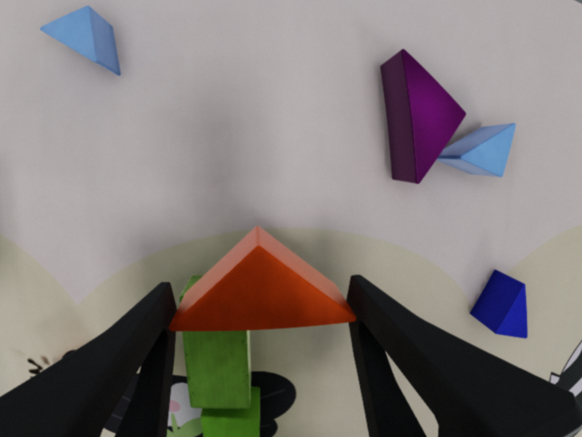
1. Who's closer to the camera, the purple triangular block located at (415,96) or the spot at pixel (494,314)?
purple triangular block located at (415,96)
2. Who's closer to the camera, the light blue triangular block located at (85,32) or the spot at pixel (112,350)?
spot at pixel (112,350)
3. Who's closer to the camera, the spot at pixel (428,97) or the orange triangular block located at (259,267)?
orange triangular block located at (259,267)
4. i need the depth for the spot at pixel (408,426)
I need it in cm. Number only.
8.2
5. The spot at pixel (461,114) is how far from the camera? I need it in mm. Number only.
130
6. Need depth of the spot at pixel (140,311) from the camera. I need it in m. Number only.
0.079
